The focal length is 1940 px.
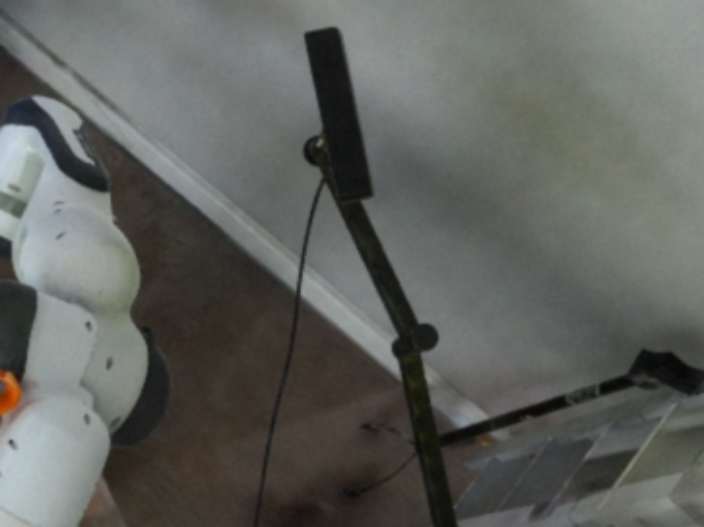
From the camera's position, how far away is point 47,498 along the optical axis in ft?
5.656

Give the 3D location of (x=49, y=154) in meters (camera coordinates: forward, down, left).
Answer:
(2.043, -0.116, 0.319)

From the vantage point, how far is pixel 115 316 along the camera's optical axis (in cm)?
186.4

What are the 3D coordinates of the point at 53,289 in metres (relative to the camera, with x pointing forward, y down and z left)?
(1.860, 0.025, 0.287)

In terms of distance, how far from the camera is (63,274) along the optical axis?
1.851m

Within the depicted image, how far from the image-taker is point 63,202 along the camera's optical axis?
77.17 inches

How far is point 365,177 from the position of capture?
1847mm

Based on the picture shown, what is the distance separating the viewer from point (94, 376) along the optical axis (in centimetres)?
180.2

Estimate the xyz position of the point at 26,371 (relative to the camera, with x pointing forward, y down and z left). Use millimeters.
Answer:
(1766, 98, 298)

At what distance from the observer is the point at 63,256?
6.085ft

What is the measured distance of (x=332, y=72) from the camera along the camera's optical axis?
186.9cm

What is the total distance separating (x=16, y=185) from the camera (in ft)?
7.011
